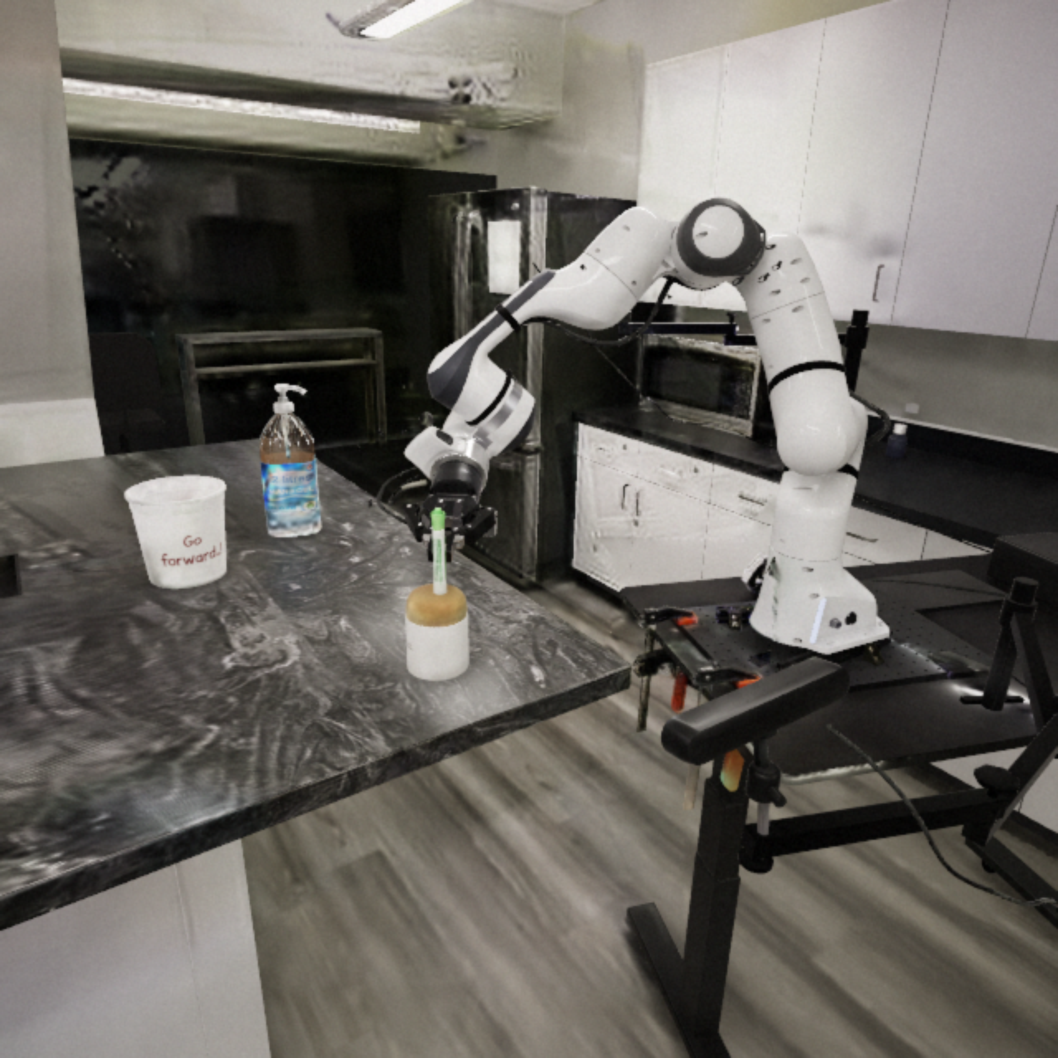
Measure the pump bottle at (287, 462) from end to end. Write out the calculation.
Physical size ≈ 24.6 cm
Edges: (283, 413), (295, 535)
Apparent size = √((295 - 283)² + (535 - 413)²) = 123 px
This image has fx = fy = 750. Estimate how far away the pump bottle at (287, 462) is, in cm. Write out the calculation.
Distance = focal length × physical size / apparent size = 750 × 24.6 / 123 = 150.0 cm
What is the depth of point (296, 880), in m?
1.928
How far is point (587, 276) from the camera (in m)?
1.086
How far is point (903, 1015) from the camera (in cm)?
162.1
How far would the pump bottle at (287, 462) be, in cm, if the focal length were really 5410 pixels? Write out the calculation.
Distance = focal length × physical size / apparent size = 5410 × 24.6 / 123 = 1082.0 cm
